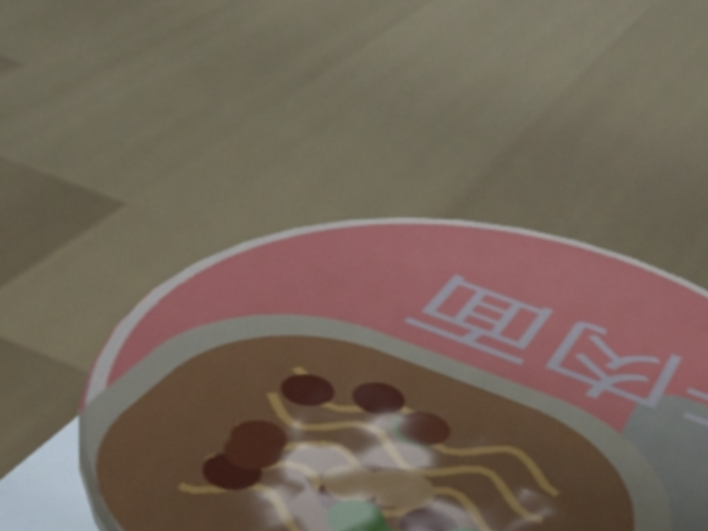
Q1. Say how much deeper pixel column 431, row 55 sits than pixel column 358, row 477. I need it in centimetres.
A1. That's about 71.2 centimeters.

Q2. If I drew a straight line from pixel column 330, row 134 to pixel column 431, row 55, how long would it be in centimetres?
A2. I get 14.7 centimeters.

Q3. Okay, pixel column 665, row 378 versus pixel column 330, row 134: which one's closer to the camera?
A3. The nearer one is pixel column 665, row 378.

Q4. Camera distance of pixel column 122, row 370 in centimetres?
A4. Approximately 21.4 centimeters.

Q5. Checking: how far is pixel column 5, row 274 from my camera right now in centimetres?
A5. Pixel column 5, row 274 sits about 63.2 centimeters away.

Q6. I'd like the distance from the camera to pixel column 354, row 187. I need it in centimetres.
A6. Estimated at 74.5 centimeters.

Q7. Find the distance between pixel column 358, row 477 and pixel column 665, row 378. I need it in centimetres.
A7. About 6.2 centimeters, straight-line.

